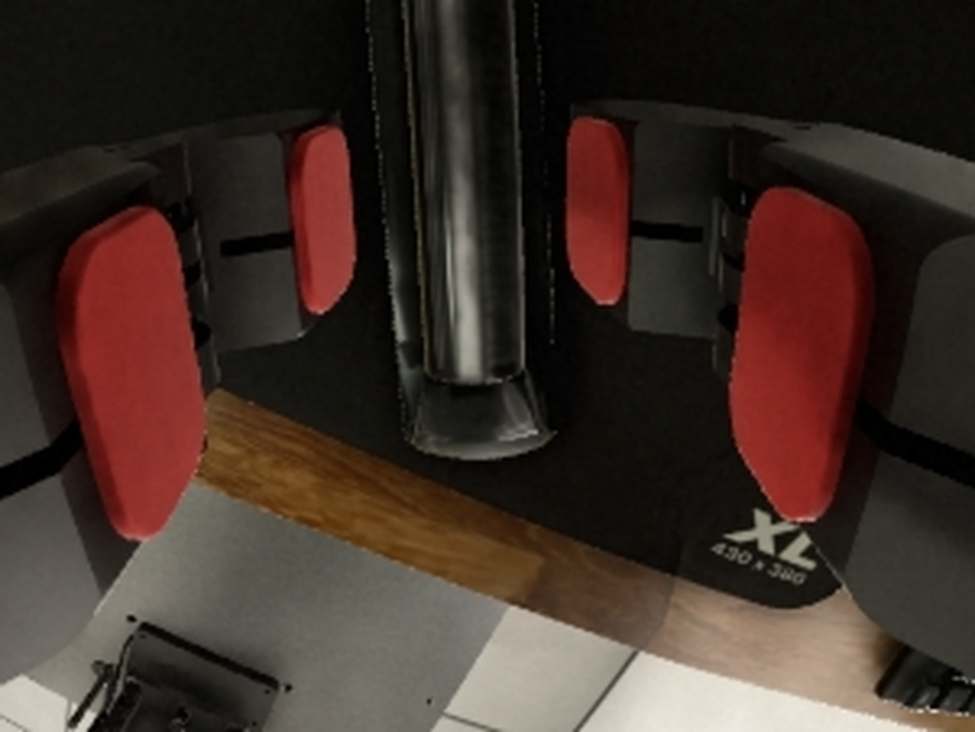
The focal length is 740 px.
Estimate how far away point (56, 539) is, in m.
0.06
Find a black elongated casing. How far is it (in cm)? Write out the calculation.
Pixel: (468, 247)
Opposite edges: (411, 125), (517, 119)
Apparent span = sqrt((517 - 411)^2 + (125 - 119)^2) = 106 px
Real span ≈ 2.8 cm
Distance from the camera = focal length * real span / apparent span = 740 * 2.8 / 106 = 19.5 cm
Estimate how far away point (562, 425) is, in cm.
23.4
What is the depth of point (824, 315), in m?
0.06
